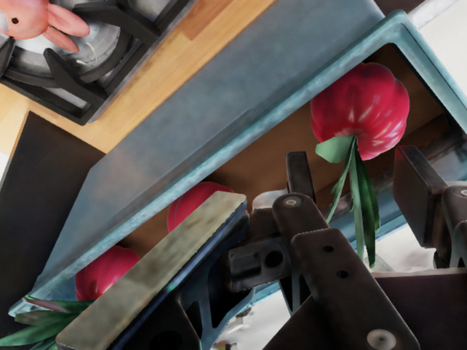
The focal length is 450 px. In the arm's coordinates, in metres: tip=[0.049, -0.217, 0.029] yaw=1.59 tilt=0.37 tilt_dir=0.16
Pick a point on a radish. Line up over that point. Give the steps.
Radish: pixel (365, 125)
Where the gripper would land: (342, 143)
Error right in the image ≈ 0.008 m
Error up in the image ≈ 0.010 m
Image right, in the arm's axes = (cos(yaw), sin(yaw)) = (cos(1.59), sin(1.59)) = (-0.019, 1.000)
Image up, in the arm's axes = (-sin(yaw), cos(yaw)) = (-1.000, -0.019)
Move = error right × image right + error up × image up = 0.008 × (-0.019, 1.000) + 0.010 × (-1.000, -0.019) = (-0.010, 0.008) m
Goal = tip + move = (0.049, -0.217) + (-0.010, 0.008) = (0.039, -0.209) m
Length of the move = √((-0.010)² + 0.008²) = 0.013 m
Lined up before the move (within 0.02 m)? 0.013 < 0.02, so yes
